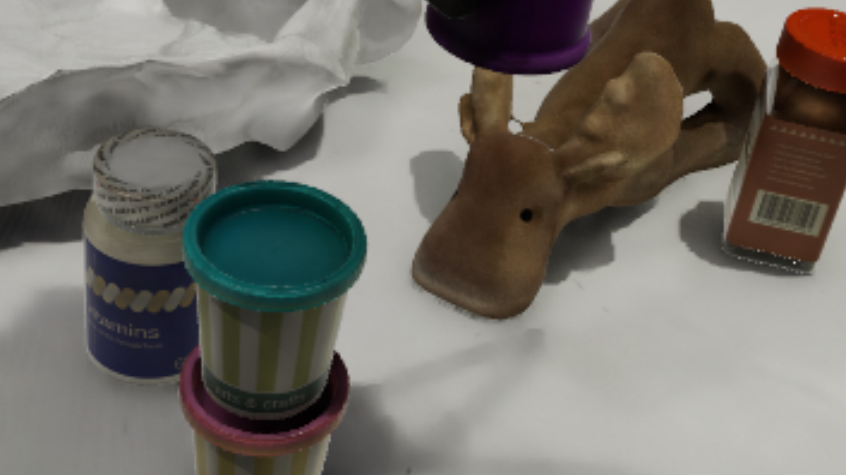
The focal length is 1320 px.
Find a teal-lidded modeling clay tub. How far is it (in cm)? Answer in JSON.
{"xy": [281, 380], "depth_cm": 37.2}
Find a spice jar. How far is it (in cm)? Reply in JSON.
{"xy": [804, 125], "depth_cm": 53.4}
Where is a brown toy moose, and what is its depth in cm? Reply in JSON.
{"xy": [621, 121], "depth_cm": 52.2}
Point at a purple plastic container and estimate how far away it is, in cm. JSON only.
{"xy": [535, 5], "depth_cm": 33.7}
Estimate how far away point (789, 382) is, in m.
0.52
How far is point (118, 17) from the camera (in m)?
0.65
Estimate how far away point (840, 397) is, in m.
0.51
